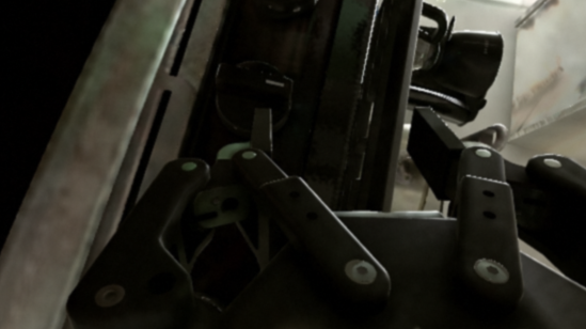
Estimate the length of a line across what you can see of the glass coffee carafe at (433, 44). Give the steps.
Physical span ≈ 13.0 cm
Edge pixels: (430, 68), (439, 7)
Apparent span = √((439 - 430)² + (68 - 7)²) = 62 px
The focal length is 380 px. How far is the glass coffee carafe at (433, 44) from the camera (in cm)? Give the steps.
Distance from the camera = focal length × physical span / apparent span = 380 × 13.0 / 62 = 79.7 cm
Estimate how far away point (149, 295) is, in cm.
7.5
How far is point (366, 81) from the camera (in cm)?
46.0
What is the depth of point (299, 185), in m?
0.100
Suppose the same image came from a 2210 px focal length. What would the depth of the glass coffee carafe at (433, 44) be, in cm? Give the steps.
Distance from the camera = focal length × physical span / apparent span = 2210 × 13.0 / 62 = 463.4 cm
